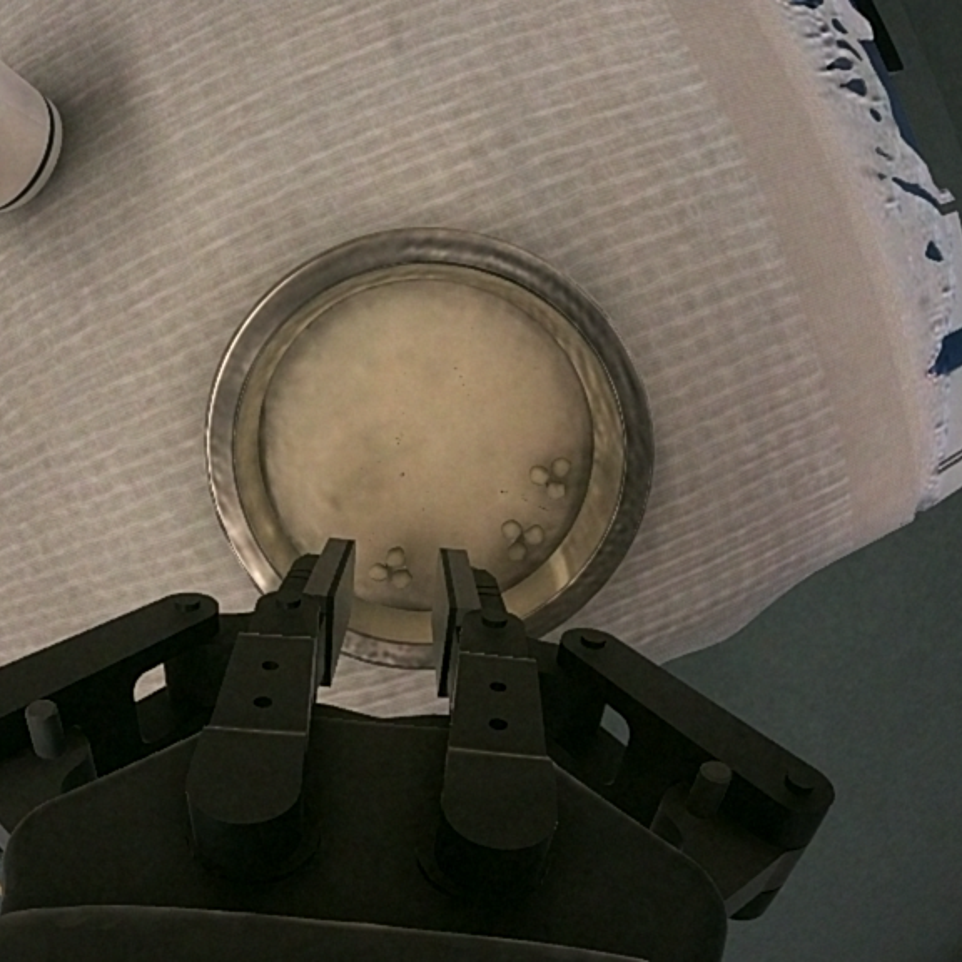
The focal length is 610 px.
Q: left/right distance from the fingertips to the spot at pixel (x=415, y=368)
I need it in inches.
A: 0.2 right
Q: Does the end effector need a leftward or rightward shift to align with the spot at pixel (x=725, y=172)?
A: right
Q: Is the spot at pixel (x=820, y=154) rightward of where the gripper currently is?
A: yes
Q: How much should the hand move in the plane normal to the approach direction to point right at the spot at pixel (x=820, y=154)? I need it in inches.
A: 6.6 right, then 5.7 up
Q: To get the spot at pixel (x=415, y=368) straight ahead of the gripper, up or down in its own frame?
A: up
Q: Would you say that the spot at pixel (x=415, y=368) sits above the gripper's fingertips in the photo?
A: yes
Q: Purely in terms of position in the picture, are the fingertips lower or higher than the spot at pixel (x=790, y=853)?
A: higher
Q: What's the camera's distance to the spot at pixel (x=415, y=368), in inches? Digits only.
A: 7.3
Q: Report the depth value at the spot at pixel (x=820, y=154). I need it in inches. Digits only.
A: 7.1
